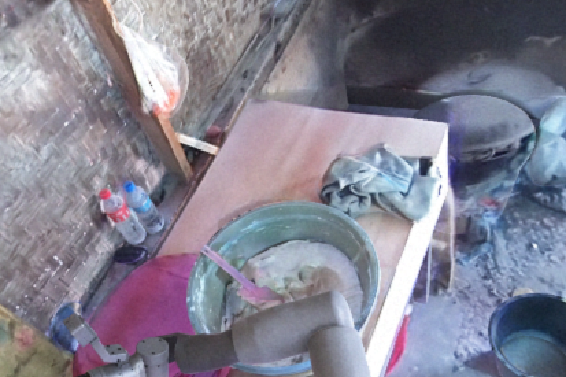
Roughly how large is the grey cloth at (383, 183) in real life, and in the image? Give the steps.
Actual span ≈ 29.7 cm
Endpoints: (323, 172), (439, 193)
Apparent span = √((439 - 323)² + (193 - 172)²) = 118 px
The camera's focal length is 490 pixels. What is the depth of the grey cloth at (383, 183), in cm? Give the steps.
Distance from the camera = focal length · actual span / apparent span = 490 · 29.7 / 118 = 123.3 cm
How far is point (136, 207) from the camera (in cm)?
148.2
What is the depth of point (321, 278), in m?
1.161
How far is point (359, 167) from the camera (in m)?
1.255
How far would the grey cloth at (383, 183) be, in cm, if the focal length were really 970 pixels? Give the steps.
Distance from the camera = focal length · actual span / apparent span = 970 · 29.7 / 118 = 244.1 cm
